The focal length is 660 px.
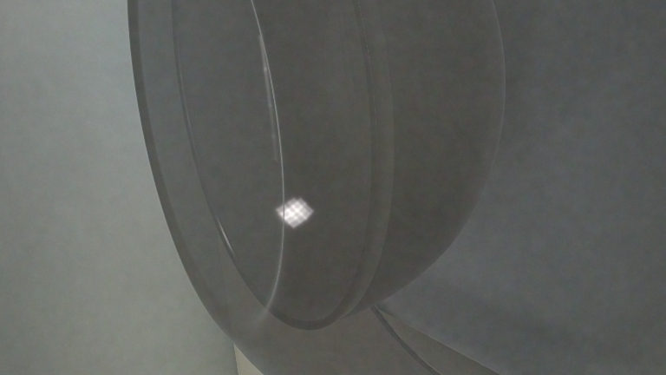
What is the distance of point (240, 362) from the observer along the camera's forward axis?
50.8 centimetres

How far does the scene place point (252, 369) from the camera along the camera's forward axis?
19.04 inches

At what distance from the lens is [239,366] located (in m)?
0.513

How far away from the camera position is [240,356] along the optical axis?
19.89 inches
